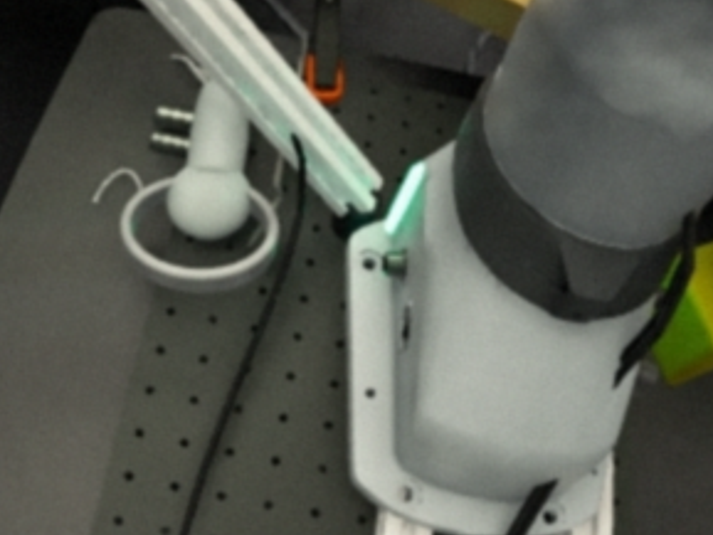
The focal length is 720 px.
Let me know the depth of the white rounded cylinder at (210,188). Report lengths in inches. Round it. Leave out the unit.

17

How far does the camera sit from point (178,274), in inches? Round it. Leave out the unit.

14

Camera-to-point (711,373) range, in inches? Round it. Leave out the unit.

19

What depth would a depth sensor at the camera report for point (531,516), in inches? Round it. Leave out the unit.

13

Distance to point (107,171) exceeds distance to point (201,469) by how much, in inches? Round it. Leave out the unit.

4

